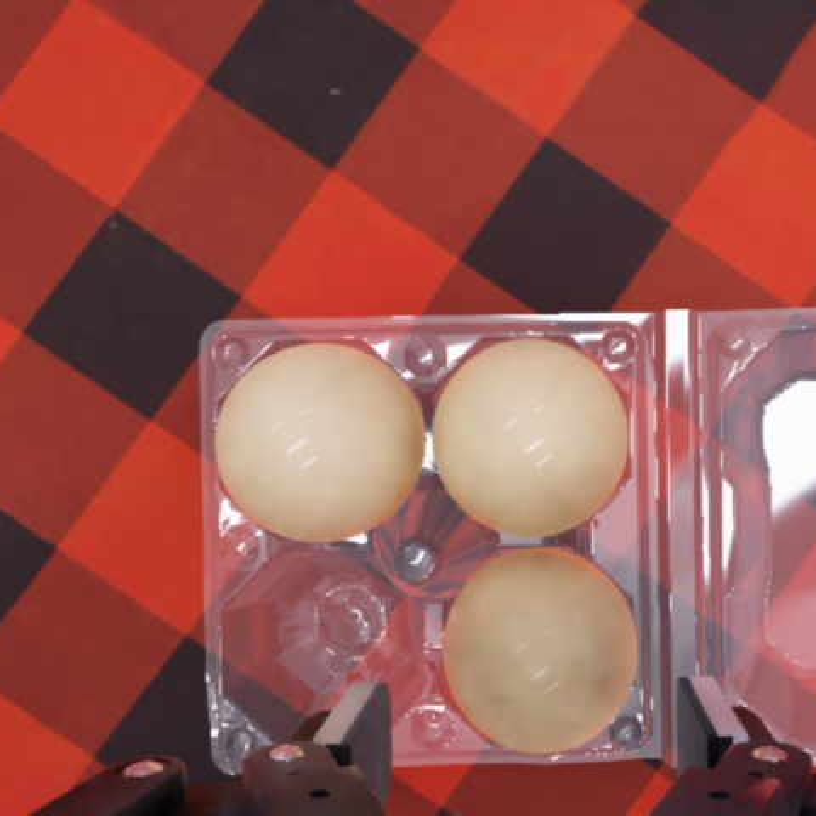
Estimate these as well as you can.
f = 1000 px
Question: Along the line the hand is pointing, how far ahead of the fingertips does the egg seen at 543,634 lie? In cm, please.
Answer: About 0.5 centimetres.

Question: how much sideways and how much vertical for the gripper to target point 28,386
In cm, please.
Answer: Left by 13.4 centimetres, up by 6.5 centimetres.

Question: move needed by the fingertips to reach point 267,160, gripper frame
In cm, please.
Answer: Left by 7.2 centimetres, up by 12.4 centimetres, forward by 7.0 centimetres.

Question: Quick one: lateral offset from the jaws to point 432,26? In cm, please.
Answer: Left by 2.9 centimetres.

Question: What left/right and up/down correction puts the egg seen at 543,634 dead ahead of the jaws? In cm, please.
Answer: Right by 0.2 centimetres, up by 1.5 centimetres.

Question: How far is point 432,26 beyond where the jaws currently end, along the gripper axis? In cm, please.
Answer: About 7.2 centimetres.

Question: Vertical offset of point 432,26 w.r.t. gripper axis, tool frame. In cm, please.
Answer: Up by 16.0 centimetres.

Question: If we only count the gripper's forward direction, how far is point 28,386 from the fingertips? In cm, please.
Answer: About 6.7 centimetres.

